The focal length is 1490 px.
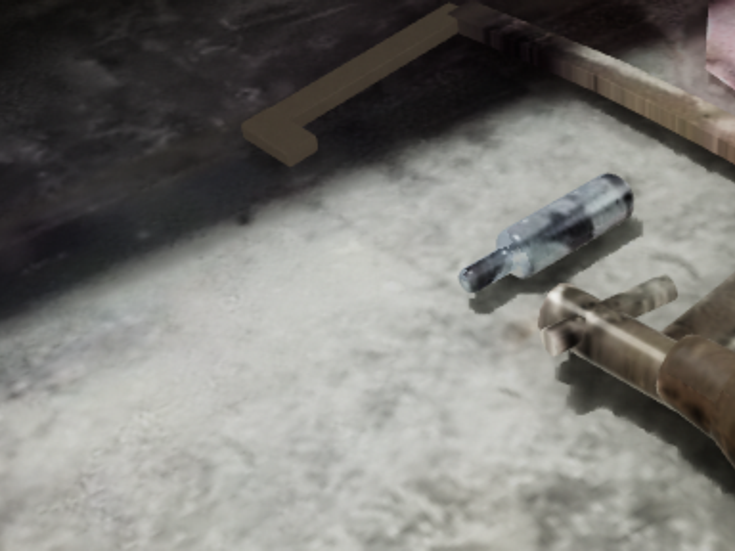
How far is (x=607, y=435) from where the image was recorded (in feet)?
0.81

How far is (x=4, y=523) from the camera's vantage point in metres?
0.25

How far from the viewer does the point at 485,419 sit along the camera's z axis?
0.25 metres

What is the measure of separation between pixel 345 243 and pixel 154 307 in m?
0.04

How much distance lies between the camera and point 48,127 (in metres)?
0.33

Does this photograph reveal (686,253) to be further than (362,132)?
No

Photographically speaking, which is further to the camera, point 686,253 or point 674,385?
point 686,253

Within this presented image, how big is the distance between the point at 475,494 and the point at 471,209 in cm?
7.1

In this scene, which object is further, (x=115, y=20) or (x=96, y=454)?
(x=115, y=20)

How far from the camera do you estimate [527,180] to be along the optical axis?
0.975ft

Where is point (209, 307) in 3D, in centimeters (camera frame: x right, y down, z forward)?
(-3.0, 0.6, 27.9)

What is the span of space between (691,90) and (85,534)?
15.7cm

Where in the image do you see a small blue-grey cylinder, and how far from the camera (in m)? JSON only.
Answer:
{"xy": [582, 226], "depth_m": 0.274}

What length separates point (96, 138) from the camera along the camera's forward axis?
1.051ft

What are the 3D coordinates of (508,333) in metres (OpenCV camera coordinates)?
(0.025, 0.010, 0.267)

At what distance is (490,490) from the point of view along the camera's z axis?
242 millimetres

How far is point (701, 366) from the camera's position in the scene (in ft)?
0.76

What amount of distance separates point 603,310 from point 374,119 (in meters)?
0.09
